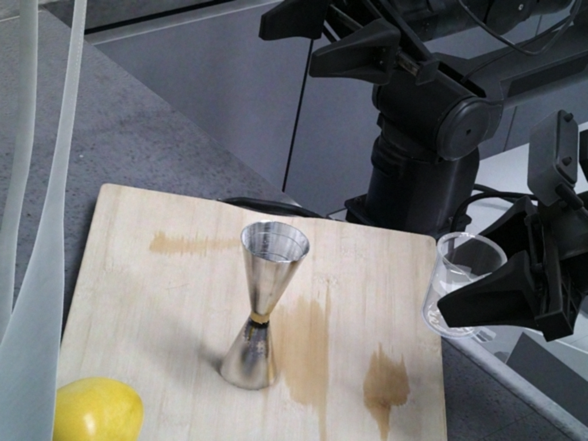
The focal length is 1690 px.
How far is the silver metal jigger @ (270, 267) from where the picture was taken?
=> 1.12 m.
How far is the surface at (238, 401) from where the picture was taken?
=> 1.16 m.
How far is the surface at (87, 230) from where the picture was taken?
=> 1.33 m.
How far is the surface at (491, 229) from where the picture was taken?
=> 1.16 m.
